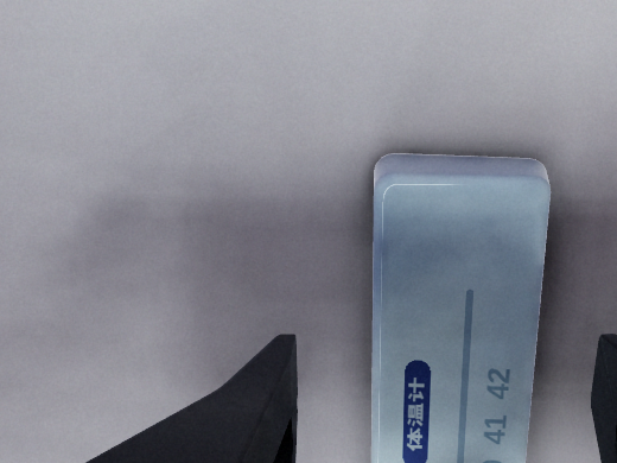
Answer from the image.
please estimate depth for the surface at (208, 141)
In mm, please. around 170mm
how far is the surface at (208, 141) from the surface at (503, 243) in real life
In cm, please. around 5.2cm
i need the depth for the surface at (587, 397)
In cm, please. around 19.1cm
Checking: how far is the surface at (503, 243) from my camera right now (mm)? around 165mm
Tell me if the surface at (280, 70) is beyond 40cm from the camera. nope
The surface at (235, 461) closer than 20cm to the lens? yep
